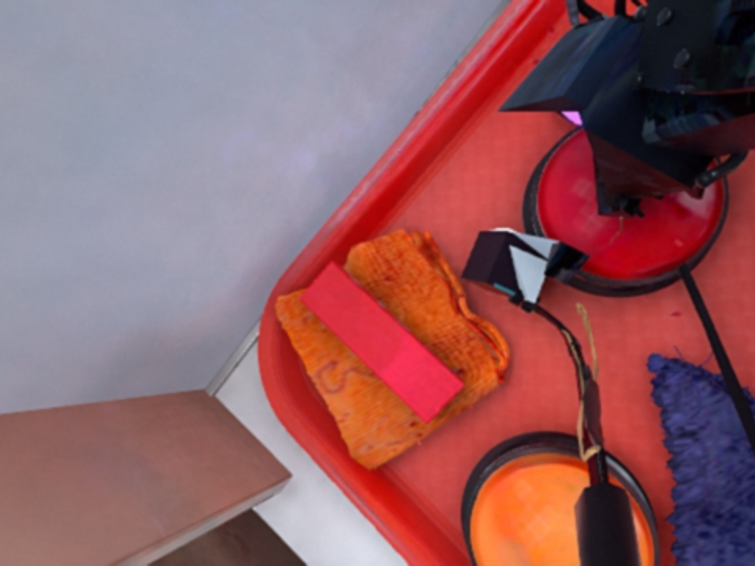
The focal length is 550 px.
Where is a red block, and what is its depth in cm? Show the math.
Location: (349, 313)
Edge pixels: (316, 278), (447, 403)
Apparent size = √((447 - 316)² + (403 - 278)²) = 181 px
Actual size ≈ 8.3 cm
Depth = focal length · actual size / apparent size = 550 · 8.3 / 181 = 25.2 cm
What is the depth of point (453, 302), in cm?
26.0
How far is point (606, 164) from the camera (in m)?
0.17
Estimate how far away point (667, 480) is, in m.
0.24
